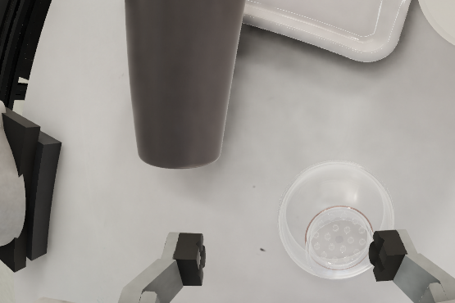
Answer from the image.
In the approach direction, what's the distance between the fingertips and the dark grey metal cup @ (x=192, y=18)? 8.1 centimeters.
Is the dark grey metal cup @ (x=192, y=18) to the gripper's left or to its right? Left.
What's the along-axis gap between the gripper tips and the clear dome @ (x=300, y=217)? 4.9 centimeters.
How far is the surface at (x=57, y=180) from me, looking through this camera? 29.3 centimeters.
From the fingertips, how far forward (along the gripper axis) is the surface at (x=34, y=212)? 10.6 centimeters.
Should the end effector go left or right so it's aligned with the clear dome? Right.
